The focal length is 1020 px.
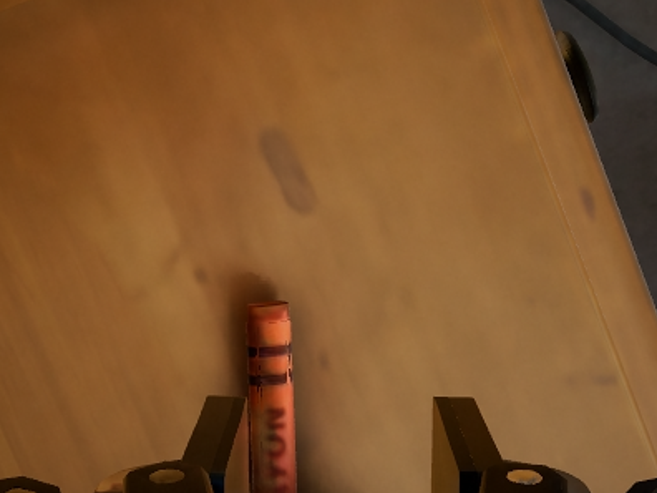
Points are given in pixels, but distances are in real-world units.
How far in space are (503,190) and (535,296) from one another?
0.03 meters

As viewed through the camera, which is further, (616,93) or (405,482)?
(616,93)

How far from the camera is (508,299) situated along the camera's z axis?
0.23 metres

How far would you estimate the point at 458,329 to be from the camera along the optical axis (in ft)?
0.77

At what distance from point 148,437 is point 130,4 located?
99 mm

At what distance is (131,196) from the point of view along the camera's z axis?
231 mm

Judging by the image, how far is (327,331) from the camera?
0.768 feet

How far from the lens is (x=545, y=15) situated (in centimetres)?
23.3

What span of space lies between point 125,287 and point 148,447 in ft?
0.12

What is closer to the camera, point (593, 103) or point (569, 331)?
point (569, 331)

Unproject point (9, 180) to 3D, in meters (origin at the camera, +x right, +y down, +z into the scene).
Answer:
(-0.072, -0.015, 0.230)

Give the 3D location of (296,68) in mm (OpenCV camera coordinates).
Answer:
(-7, -40, 227)

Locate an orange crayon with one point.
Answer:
(267, 352)

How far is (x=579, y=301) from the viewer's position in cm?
23.3

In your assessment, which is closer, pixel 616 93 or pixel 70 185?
pixel 70 185

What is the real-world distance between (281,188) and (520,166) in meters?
0.05

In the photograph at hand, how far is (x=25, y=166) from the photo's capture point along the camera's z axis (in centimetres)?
23.0

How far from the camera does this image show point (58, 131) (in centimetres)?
22.9
